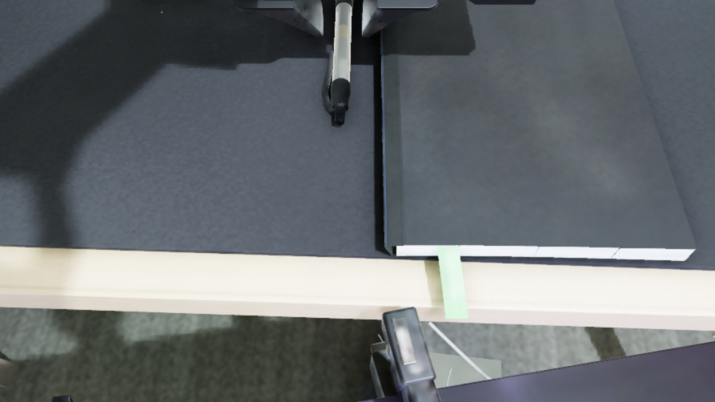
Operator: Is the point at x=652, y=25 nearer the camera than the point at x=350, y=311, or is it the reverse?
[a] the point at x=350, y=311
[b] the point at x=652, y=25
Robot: a
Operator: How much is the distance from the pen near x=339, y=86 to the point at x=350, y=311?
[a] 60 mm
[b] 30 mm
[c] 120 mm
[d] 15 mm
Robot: c
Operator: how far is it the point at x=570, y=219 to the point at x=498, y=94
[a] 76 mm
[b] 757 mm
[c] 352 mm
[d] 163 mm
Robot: a
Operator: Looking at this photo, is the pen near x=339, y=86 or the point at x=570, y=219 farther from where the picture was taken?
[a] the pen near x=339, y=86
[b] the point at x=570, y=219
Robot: a
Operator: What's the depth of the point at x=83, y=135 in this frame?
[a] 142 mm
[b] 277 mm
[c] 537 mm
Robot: b
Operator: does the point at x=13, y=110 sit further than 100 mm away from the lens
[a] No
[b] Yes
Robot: b
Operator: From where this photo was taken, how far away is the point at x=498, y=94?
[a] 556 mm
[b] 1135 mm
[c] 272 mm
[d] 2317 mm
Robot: c
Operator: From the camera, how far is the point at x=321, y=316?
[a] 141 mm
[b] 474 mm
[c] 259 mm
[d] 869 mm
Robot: c
